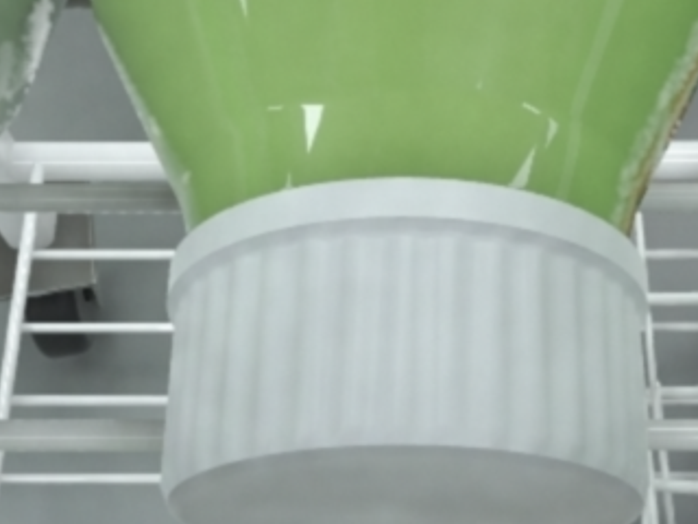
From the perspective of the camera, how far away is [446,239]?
0.078 meters

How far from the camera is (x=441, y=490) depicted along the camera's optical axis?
3.16 inches

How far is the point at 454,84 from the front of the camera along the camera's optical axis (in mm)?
81

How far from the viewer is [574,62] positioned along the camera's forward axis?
84mm

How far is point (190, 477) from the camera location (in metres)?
0.080

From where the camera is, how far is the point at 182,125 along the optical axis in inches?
3.54

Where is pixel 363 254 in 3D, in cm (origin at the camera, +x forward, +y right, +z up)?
(7.8, 0.1, 0.0)

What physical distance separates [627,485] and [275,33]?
34 mm

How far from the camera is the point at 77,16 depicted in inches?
23.35

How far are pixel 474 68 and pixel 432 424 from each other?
0.072 feet

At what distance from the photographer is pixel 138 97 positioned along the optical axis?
96mm

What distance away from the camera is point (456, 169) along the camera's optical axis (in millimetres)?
81

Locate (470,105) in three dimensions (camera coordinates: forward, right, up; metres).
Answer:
(0.081, 0.007, 0.009)

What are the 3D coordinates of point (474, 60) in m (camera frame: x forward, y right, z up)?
(0.081, 0.008, 0.012)

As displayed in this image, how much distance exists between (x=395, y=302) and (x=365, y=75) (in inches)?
0.57

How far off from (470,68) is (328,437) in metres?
0.024
